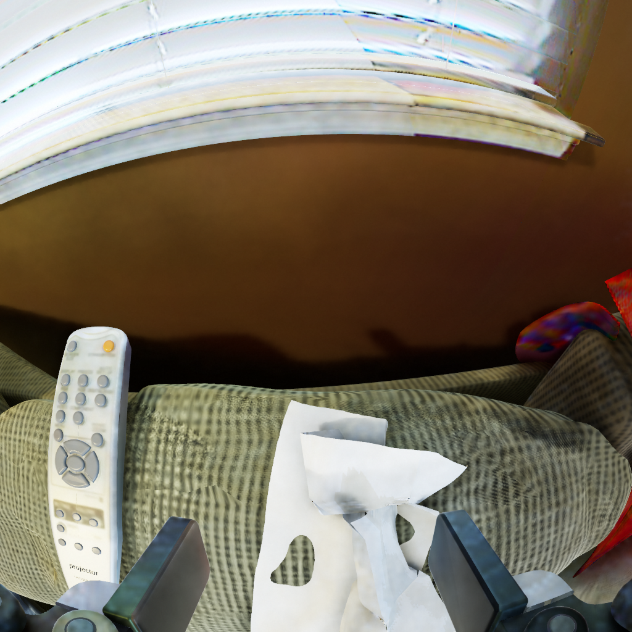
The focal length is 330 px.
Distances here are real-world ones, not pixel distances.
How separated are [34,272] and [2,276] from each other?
0.105 meters

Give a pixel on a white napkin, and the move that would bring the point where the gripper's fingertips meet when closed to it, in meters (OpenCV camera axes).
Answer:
[319,444], offset (0.000, -0.019, 0.028)

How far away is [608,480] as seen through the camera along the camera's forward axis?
0.119 m

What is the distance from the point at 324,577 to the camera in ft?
0.376

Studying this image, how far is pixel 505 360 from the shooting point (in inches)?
35.87

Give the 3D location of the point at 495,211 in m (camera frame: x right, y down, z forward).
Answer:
(0.269, -0.157, 0.420)

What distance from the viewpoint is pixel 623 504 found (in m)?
0.111

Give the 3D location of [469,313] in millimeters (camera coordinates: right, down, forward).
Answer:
(335, -5, 657)

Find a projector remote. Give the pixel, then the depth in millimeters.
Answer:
[84,424], 135 millimeters

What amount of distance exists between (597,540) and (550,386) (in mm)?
123

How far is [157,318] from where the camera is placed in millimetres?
592

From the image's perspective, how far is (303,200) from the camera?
39.9 centimetres

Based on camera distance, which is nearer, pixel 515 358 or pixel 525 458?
pixel 525 458

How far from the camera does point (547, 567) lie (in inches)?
4.23

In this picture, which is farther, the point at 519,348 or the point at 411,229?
the point at 411,229

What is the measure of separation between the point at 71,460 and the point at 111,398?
0.042 m

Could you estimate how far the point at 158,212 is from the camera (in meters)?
0.389

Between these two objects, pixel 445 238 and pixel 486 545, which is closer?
pixel 486 545

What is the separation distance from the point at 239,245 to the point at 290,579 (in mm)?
419
